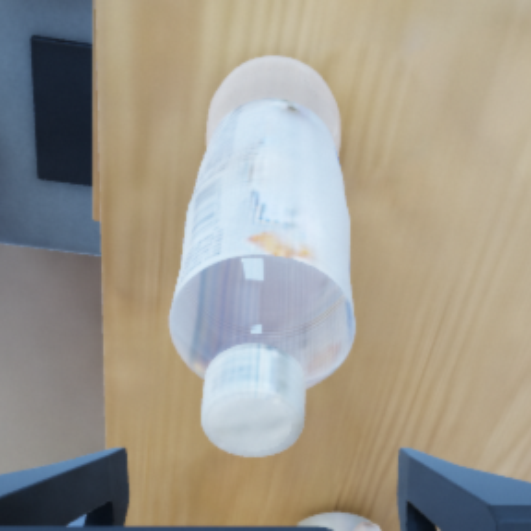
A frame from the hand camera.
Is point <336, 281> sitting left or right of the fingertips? Right.
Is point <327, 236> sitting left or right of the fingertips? Right.
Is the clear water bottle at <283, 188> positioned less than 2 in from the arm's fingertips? no
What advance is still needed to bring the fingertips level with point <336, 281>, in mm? Approx. 64 mm.
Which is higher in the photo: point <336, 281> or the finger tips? Point <336, 281> is higher in the photo.
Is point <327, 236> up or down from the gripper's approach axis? It's up.
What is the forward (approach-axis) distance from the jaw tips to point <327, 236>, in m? Roughly 0.083 m ahead of the tips.
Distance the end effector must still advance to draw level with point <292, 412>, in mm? It's 30 mm.
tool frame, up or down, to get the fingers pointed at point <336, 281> It's up in the gripper's frame.
